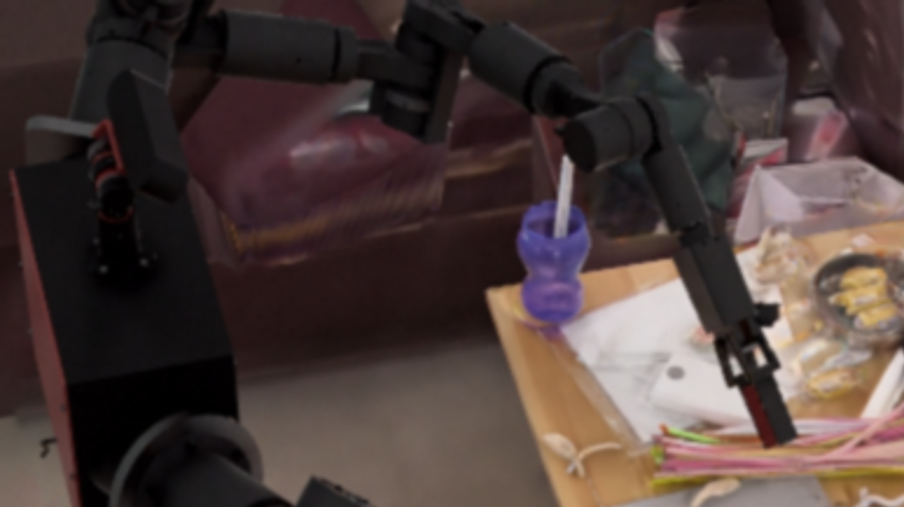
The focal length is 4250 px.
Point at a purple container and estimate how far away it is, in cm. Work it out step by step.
Position in the image: (561, 265)
Edge pixels: (553, 200), (553, 321)
Size in the image = 321 - 200 = 121 px
Real size ≈ 14.4 cm
Depth = focal length · real size / size in the image = 4250 · 14.4 / 121 = 505.8 cm
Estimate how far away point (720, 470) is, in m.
4.719
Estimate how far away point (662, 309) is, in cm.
492.3
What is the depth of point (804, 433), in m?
4.733
